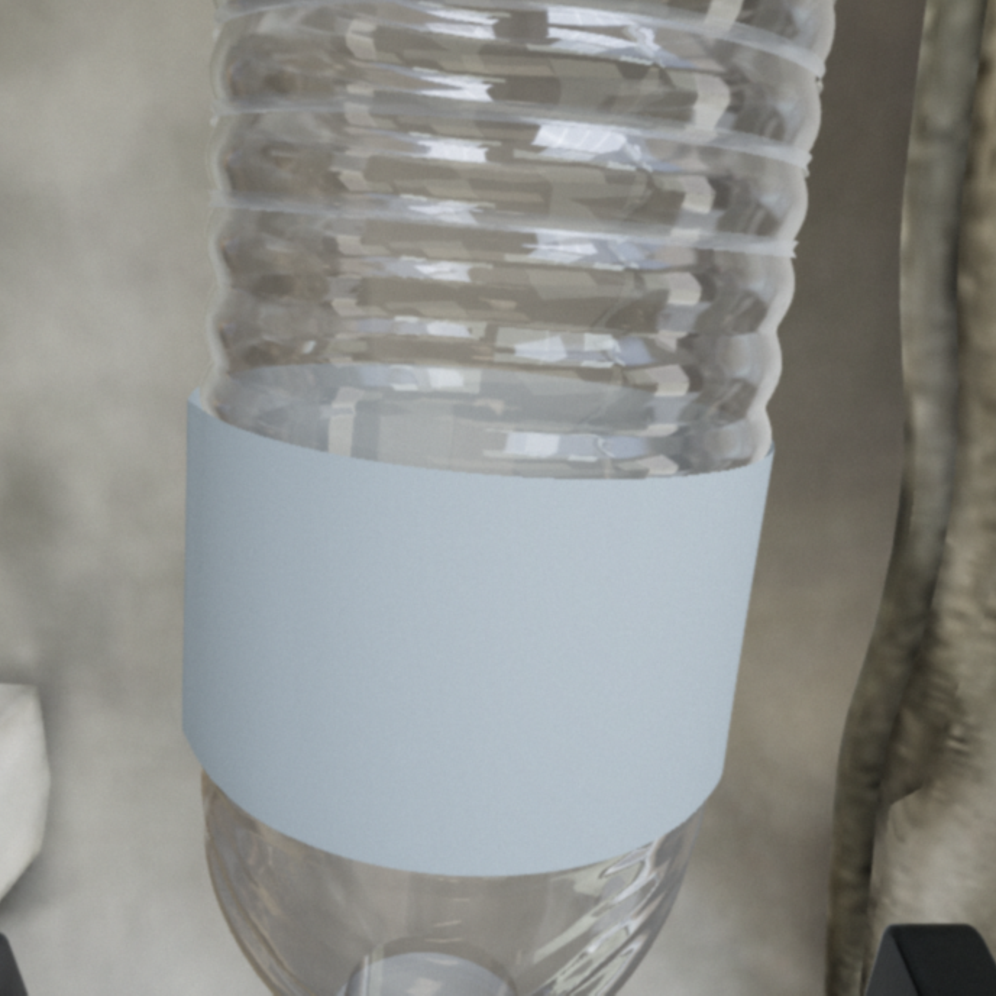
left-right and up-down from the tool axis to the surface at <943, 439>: right 4.5 centimeters, up 4.2 centimeters
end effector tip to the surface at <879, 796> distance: 5.2 centimeters
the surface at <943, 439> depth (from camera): 8.9 centimeters
